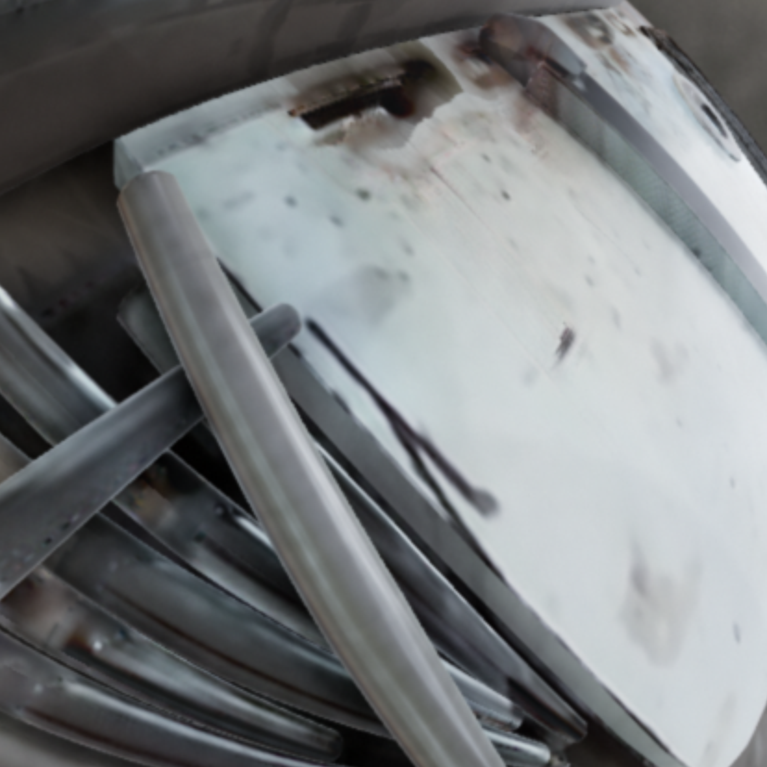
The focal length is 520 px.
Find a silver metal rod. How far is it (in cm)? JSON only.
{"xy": [191, 321], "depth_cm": 7.5}
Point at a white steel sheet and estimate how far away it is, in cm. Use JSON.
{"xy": [491, 352], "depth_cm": 12.7}
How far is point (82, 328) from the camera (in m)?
0.103
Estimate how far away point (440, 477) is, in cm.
10.6
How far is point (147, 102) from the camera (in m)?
0.121
